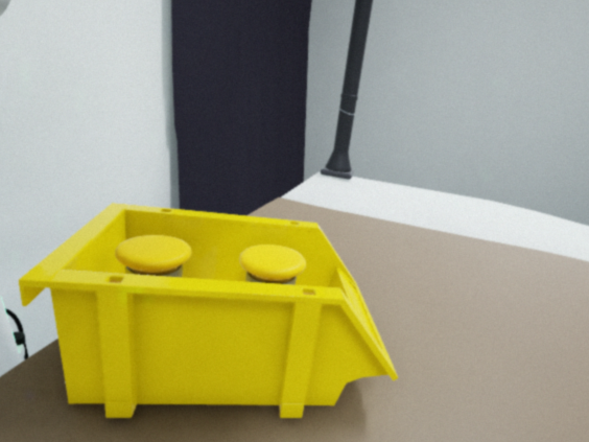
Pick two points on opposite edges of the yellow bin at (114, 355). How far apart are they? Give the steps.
True size ≈ 16.9 cm
Edge pixels: (53, 310), (368, 310)
Apparent size = 368 - 53 = 315 px
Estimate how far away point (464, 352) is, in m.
0.30
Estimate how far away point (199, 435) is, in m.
0.20
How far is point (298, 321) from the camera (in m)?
0.19
